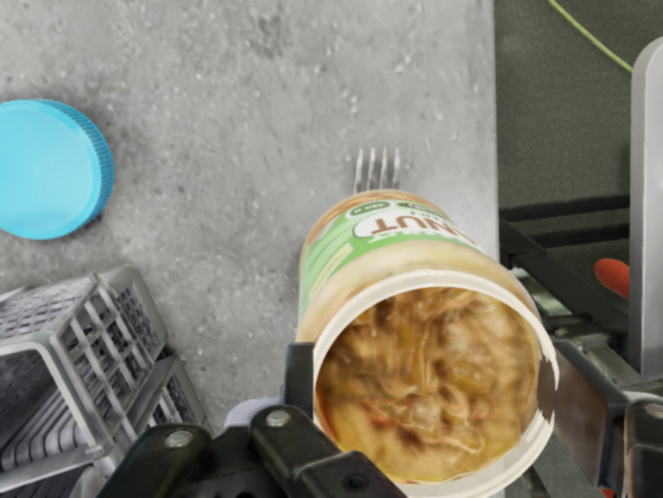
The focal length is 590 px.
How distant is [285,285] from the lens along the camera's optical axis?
13.51 inches

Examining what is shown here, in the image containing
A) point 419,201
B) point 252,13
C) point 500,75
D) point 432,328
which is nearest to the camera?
point 432,328

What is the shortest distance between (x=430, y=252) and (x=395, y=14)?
189 mm

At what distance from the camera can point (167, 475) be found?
10.0 cm

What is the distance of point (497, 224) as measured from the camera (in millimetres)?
336

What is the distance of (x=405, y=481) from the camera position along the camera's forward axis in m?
0.167

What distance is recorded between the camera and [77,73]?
311 millimetres

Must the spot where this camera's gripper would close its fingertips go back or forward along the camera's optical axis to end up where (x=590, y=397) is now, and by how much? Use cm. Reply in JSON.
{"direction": "back", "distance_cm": 3.5}

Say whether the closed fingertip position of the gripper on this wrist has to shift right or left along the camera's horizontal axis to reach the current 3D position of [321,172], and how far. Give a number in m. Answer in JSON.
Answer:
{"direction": "left", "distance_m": 0.032}

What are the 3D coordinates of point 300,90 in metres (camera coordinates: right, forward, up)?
(-0.016, 0.315, 0.084)

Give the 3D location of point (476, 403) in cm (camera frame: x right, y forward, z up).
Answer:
(4.2, 17.1, -4.4)

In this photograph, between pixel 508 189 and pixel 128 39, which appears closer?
pixel 128 39

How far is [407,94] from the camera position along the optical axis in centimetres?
31.7

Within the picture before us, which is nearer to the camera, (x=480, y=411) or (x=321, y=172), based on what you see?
(x=480, y=411)

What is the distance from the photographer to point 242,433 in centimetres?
12.2

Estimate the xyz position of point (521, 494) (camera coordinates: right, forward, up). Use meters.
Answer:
(0.484, 1.508, -0.625)

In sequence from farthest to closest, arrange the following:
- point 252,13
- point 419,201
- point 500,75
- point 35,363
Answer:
point 500,75
point 35,363
point 252,13
point 419,201

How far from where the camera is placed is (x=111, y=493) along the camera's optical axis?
95 millimetres

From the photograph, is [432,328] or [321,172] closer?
[432,328]

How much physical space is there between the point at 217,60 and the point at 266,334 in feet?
0.510

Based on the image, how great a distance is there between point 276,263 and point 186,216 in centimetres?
5.7

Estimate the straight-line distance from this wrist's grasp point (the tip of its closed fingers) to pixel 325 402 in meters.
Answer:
0.030

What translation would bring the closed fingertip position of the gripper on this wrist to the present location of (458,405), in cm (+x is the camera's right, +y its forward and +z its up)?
(1.0, 0.0, -1.2)

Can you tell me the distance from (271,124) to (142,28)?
8.1 centimetres

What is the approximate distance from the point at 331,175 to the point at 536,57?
1063 mm

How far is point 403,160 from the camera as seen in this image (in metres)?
0.326

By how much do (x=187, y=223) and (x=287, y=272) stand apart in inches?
2.47
